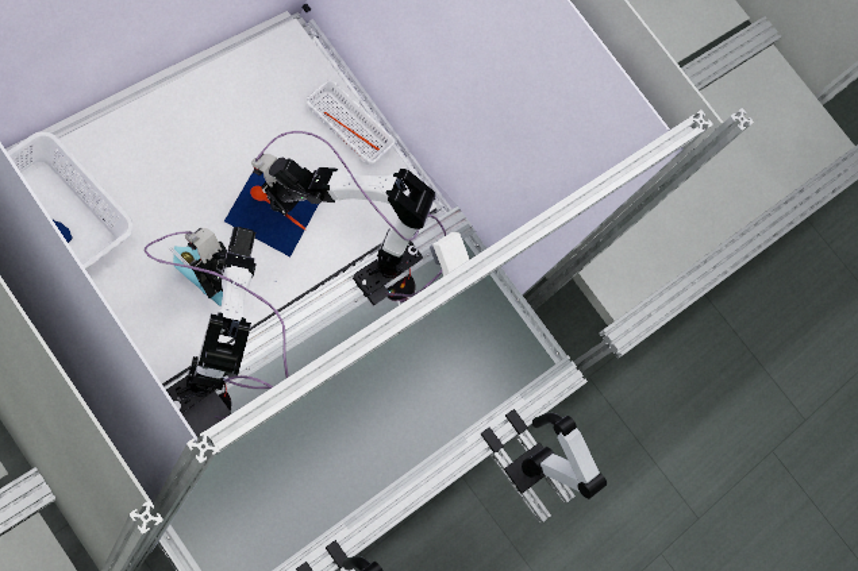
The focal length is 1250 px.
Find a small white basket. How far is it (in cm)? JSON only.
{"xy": [330, 85], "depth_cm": 351.8}
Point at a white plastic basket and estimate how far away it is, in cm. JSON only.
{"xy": [91, 230], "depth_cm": 318.5}
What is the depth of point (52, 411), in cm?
237.6
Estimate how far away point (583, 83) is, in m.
2.823
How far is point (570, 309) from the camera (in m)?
4.385
